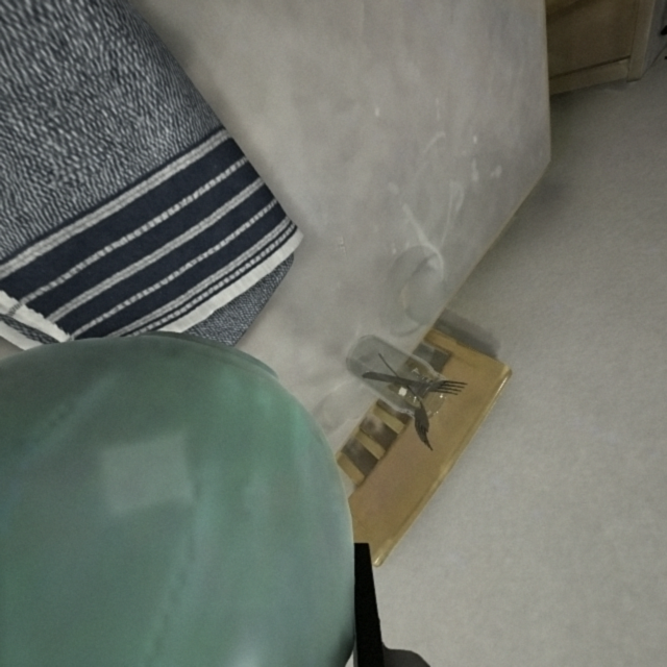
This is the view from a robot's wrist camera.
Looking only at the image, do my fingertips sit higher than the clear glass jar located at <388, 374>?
no
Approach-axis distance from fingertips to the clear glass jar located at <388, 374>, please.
around 27.3 centimeters
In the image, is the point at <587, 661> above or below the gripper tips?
below
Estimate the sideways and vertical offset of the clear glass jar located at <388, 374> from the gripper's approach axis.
right by 6.9 centimeters; down by 2.3 centimeters
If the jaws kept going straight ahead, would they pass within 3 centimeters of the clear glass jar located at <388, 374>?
no
